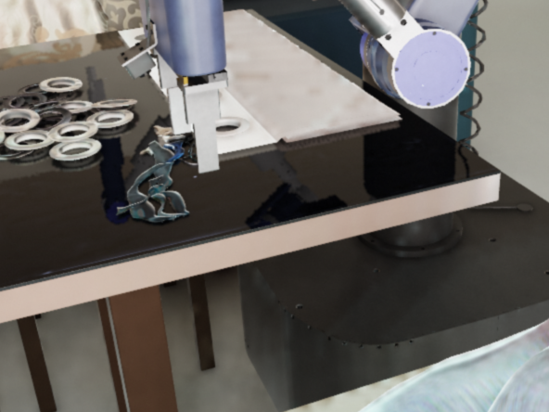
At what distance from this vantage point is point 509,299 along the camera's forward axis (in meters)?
1.24

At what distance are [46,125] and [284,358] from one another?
0.55m

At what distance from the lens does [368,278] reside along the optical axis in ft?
4.33

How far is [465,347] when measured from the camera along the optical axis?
3.989 feet

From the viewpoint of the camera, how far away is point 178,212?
846 mm

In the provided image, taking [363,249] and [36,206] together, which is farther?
[363,249]

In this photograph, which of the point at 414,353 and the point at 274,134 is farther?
the point at 414,353

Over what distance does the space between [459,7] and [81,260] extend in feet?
1.46

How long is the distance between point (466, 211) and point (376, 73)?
778mm

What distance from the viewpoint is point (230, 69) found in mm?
1247

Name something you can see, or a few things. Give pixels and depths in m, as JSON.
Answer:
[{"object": "keys", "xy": [166, 160], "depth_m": 0.971}, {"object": "white ring", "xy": [78, 84], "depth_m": 1.226}]

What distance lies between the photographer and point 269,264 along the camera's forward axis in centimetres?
137.6

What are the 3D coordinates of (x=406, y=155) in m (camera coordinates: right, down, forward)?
(0.158, -0.061, 0.943)

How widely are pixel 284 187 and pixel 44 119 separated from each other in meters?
0.42

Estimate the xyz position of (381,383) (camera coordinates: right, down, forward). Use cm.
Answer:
(14.1, 23.3, 103.9)

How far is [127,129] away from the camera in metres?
1.07

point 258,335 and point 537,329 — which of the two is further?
point 258,335

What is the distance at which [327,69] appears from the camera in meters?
1.21
